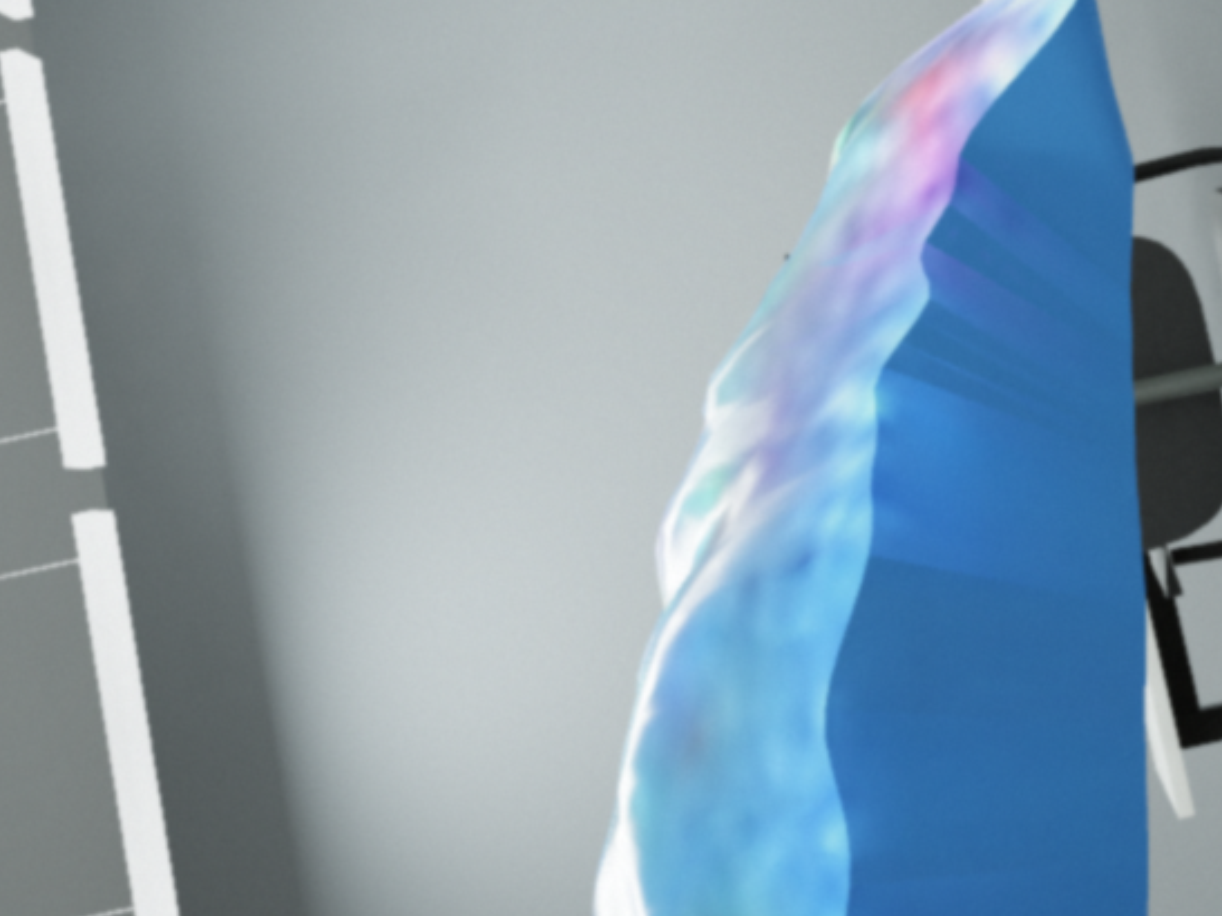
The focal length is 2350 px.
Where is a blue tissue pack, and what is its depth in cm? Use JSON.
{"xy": [928, 742], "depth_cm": 17.6}
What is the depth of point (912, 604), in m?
0.17
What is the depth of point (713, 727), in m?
0.18
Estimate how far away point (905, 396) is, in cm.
18.8
